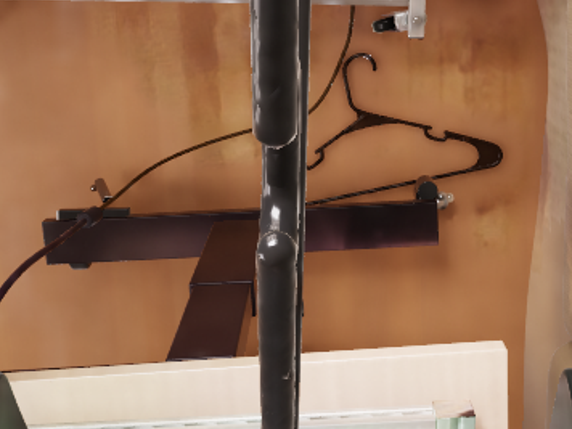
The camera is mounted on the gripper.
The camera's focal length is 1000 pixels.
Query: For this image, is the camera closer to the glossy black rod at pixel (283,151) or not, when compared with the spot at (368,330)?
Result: Yes
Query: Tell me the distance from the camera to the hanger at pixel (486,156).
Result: 1.67 meters
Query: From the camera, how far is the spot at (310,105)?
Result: 1.66 meters
